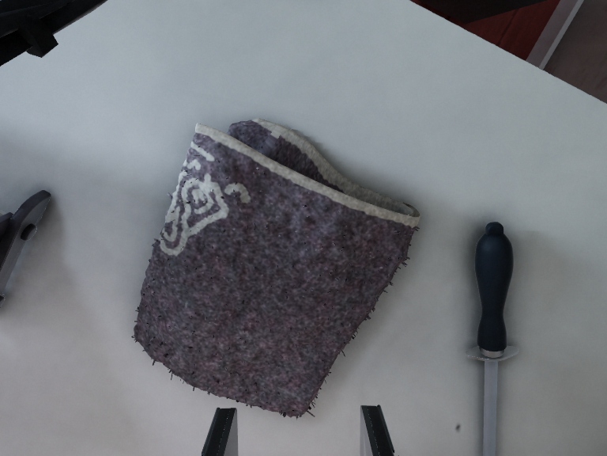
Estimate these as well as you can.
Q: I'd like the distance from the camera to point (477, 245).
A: 31.7cm
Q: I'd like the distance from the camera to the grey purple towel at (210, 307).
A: 30.2cm
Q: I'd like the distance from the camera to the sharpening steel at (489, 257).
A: 30.8cm
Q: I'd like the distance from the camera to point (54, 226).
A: 33.3cm
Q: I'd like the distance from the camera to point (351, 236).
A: 28.7cm
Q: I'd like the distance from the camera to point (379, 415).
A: 14.5cm
